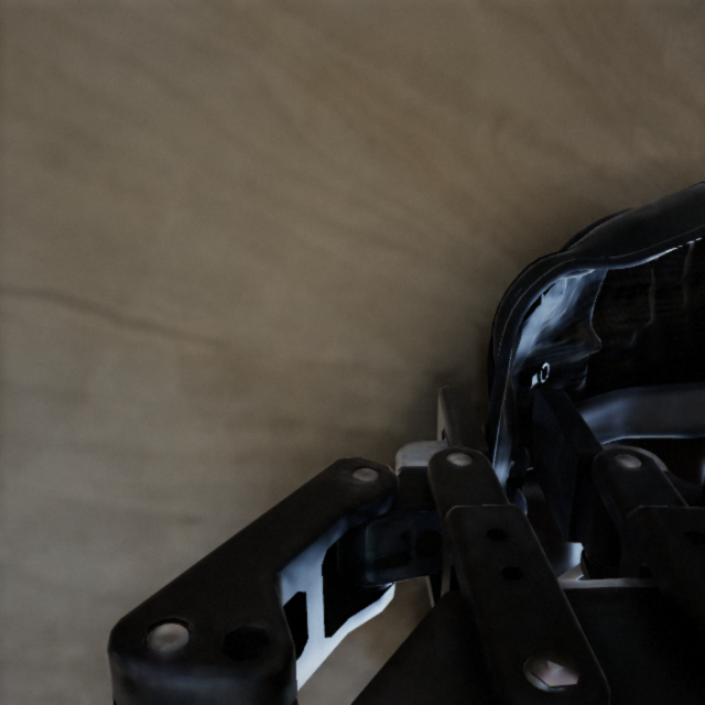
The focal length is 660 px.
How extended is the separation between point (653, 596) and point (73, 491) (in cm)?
10.3

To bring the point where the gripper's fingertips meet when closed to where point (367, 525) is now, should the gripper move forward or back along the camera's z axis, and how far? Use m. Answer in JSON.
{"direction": "back", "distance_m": 0.054}

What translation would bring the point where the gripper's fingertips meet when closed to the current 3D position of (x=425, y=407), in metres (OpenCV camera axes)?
(-0.018, -0.003, 0.008)

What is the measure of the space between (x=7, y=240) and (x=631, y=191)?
193 millimetres

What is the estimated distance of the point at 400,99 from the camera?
16.1cm

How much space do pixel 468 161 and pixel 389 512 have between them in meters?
0.103

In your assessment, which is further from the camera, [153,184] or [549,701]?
[153,184]

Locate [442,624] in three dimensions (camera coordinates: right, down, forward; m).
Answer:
(0.012, 0.037, 0.089)

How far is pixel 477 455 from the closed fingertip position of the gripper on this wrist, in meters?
0.047

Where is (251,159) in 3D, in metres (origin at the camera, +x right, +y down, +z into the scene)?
(-0.021, -0.041, 0.140)

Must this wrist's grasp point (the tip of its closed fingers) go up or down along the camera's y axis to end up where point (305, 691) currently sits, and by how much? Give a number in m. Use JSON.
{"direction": "down", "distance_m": 0.068}

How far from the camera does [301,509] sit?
0.359ft

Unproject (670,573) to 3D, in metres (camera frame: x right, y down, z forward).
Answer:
(0.043, 0.030, 0.089)

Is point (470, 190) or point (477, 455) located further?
point (470, 190)

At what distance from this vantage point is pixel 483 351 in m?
0.189

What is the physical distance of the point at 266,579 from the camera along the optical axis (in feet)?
0.302

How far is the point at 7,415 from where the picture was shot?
0.387ft

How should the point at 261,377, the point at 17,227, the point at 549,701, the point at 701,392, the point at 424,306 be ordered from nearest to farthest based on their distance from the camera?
the point at 549,701 → the point at 17,227 → the point at 261,377 → the point at 424,306 → the point at 701,392

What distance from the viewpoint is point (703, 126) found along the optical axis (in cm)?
24.5

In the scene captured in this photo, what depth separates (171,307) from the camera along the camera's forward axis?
0.133m

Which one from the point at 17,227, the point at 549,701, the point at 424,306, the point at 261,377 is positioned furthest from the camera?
the point at 424,306

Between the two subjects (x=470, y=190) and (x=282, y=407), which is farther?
(x=470, y=190)

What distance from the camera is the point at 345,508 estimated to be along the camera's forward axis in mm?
111

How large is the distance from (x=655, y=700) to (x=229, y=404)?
0.317 ft

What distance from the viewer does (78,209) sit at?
121mm

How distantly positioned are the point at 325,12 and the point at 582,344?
0.373 ft

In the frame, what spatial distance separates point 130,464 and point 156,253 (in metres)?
0.043
